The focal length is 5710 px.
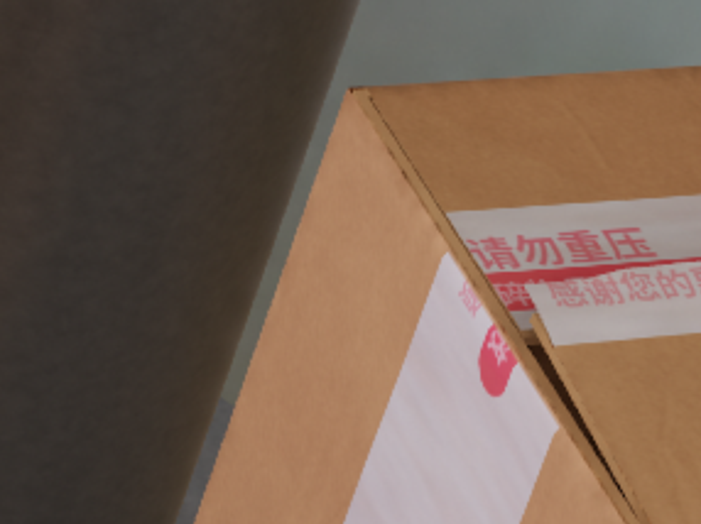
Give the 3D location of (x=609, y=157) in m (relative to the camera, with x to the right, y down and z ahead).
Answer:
(0.049, -0.020, 1.083)

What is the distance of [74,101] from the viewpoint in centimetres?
157.7

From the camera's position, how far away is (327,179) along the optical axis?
1085mm

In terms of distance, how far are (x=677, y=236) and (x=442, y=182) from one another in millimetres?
46

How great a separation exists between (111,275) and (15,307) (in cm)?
2.9

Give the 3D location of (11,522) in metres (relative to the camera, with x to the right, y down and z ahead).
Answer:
(-0.100, 0.077, 1.676)

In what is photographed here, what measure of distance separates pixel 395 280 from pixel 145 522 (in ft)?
2.155

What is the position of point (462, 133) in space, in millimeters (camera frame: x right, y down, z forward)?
(21, -24, 1075)

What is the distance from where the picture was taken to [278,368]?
1107 millimetres

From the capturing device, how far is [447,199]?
3.470ft

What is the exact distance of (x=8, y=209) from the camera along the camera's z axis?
1.601 meters

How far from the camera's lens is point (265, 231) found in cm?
165.7

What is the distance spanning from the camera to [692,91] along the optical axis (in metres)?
1.106

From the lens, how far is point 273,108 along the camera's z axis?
160.7 cm

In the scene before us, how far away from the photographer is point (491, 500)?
1040 millimetres
